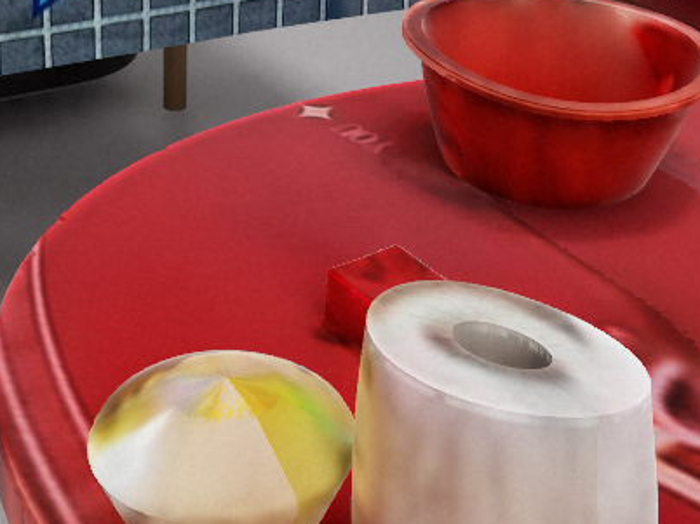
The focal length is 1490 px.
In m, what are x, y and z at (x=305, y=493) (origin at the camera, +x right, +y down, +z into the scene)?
(-0.015, 0.078, 0.507)

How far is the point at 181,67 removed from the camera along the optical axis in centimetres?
197.6

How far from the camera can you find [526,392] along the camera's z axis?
47.9 centimetres

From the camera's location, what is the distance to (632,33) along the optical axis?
2.923 ft

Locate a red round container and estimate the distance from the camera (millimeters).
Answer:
(608, 108), 758 millimeters

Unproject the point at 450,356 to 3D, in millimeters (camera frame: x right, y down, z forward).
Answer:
(33, 31, 493)

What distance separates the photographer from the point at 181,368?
54.3cm

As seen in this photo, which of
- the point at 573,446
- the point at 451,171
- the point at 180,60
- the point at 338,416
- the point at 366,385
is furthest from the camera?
the point at 180,60

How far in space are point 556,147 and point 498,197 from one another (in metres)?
0.055

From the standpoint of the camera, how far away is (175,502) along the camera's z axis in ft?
1.639

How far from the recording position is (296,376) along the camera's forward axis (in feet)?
1.800

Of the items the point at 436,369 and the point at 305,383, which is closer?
the point at 436,369

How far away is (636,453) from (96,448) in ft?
0.610

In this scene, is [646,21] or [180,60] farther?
[180,60]

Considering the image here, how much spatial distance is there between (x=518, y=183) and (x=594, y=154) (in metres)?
0.046

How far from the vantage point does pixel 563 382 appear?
1.602ft

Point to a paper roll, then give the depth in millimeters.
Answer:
(509,443), 472 millimeters

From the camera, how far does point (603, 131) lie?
2.536 feet

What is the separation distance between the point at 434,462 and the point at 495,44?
0.468m
